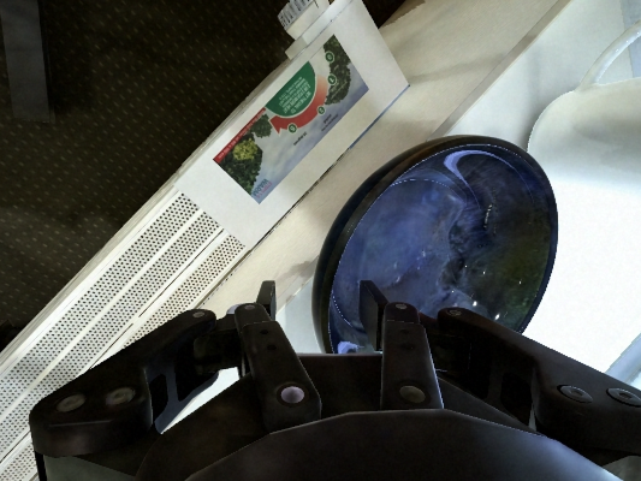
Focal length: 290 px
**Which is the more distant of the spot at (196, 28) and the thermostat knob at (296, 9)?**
The spot at (196, 28) sits farther back.

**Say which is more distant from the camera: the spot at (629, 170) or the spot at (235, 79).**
The spot at (235, 79) is the more distant one.

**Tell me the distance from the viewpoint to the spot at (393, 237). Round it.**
0.24 m or so.

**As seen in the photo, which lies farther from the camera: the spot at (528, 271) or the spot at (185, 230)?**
The spot at (185, 230) is further.

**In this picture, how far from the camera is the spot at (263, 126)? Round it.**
Looks like 0.34 m.

